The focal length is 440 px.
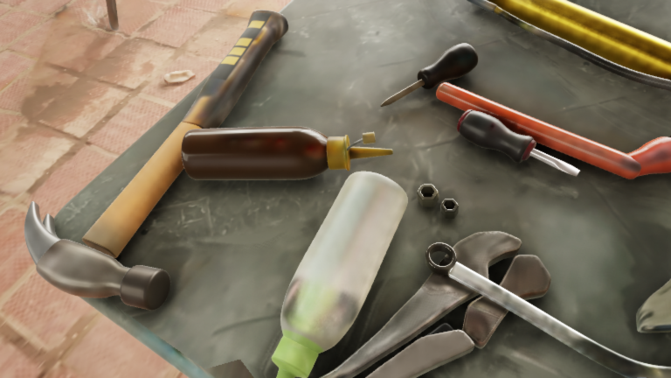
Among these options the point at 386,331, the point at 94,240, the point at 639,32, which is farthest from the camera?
the point at 639,32

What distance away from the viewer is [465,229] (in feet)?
1.04

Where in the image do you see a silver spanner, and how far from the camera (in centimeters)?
(625, 363), 24.1 centimeters

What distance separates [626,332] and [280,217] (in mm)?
236

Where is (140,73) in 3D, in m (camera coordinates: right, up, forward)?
(-0.758, 0.446, 1.726)

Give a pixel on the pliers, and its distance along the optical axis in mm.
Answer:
(450, 297), 271 mm

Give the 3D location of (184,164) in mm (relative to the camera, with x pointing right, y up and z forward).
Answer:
(-116, 19, 341)

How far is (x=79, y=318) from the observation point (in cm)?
110.0

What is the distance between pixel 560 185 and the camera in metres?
0.33

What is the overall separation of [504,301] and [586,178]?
0.14m

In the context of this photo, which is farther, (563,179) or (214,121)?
(214,121)

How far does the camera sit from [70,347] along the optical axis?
3.460 feet

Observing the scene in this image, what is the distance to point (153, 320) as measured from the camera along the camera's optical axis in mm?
296

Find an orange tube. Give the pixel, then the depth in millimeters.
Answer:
(525, 124), 353 millimeters

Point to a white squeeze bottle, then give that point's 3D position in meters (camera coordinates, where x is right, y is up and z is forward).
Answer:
[349, 243], at (0.008, -0.033, 0.270)

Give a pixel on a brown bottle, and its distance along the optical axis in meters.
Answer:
(206, 149), 0.336 meters

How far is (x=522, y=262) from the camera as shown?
28.5 cm

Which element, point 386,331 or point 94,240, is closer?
point 386,331

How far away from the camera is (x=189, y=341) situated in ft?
0.93

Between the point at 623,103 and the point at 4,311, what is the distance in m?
1.39

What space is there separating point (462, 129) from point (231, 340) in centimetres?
23.4

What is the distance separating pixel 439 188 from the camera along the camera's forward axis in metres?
0.34
